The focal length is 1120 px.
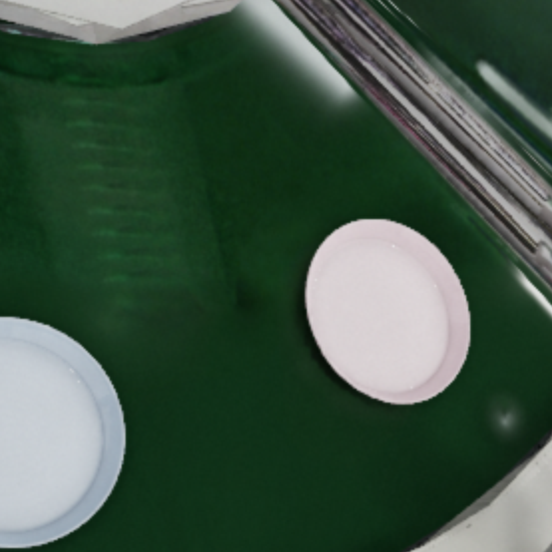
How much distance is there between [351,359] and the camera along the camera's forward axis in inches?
40.59

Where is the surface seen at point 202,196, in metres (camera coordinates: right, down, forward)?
(-0.066, -0.070, 1.020)

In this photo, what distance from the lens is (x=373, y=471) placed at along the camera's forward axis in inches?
39.65

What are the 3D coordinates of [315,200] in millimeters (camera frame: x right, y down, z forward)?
(38, -70, 1075)

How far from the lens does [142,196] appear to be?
993 mm

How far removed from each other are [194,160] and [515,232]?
36.6 centimetres

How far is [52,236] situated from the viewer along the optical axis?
942 millimetres

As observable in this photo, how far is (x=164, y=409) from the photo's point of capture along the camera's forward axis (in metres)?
0.935

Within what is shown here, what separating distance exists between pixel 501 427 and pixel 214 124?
1.310 feet

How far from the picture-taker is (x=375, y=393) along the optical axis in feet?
3.353

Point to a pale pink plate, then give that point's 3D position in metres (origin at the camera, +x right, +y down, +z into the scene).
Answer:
[391,291], at (0.111, 0.016, 1.076)

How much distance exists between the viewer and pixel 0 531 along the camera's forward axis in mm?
837

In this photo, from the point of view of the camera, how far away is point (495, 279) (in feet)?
3.757
